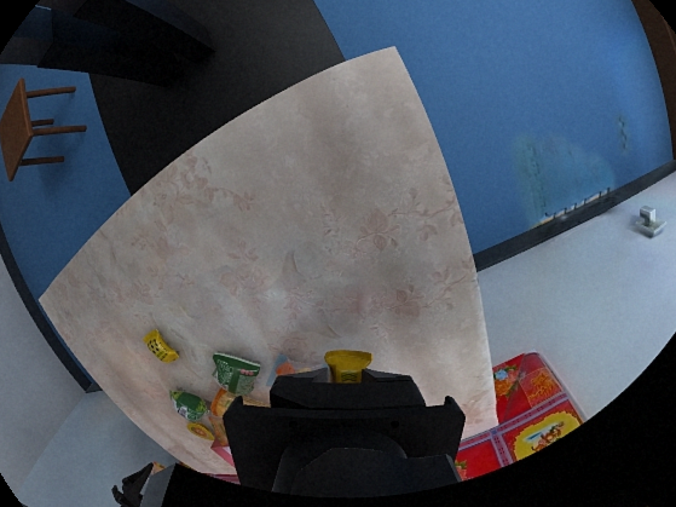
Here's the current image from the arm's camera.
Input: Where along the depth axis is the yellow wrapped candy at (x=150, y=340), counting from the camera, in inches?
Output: 10.9 in
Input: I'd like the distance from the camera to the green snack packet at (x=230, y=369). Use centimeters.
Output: 26.8 cm
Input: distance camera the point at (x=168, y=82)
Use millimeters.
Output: 461 mm
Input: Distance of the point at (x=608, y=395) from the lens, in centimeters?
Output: 25.3 cm
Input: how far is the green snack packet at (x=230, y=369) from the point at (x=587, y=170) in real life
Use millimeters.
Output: 1203 mm
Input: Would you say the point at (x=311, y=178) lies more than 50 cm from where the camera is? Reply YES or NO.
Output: NO
